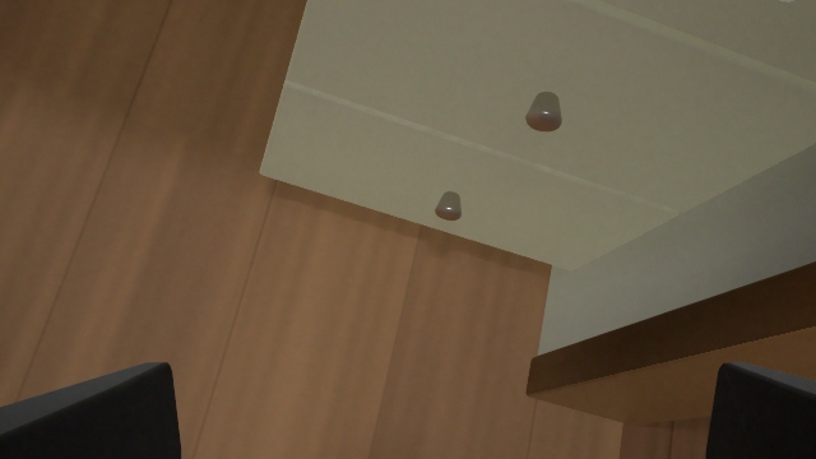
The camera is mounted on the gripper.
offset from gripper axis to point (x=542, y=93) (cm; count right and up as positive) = [+8.2, -4.4]
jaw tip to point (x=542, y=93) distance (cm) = 44.2
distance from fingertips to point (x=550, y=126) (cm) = 43.8
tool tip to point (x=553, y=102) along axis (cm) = 42.6
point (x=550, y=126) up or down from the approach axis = down
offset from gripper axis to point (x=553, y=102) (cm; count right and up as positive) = [+8.9, -4.9]
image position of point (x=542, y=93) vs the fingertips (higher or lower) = higher
